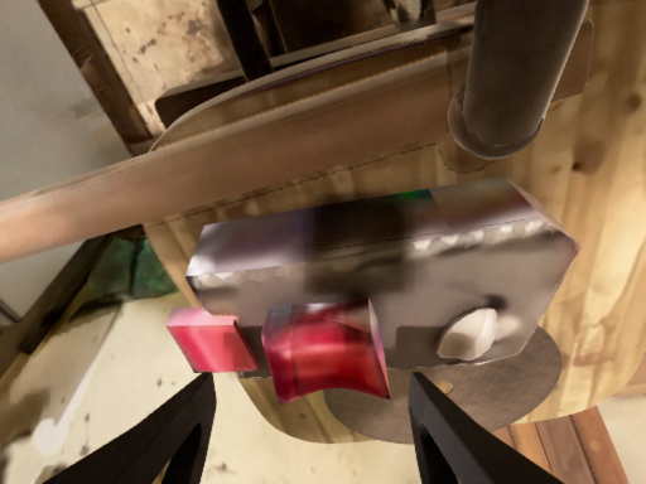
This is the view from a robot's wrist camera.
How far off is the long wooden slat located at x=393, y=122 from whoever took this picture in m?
0.147 meters.
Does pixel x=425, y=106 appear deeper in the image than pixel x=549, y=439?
No
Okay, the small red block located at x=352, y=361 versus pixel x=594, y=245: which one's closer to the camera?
The nearer one is the small red block located at x=352, y=361.
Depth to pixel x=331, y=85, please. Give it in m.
0.156 meters or so.
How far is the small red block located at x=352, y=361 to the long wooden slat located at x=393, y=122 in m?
~0.096 meters
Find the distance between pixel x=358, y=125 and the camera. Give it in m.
0.148 meters, roughly.
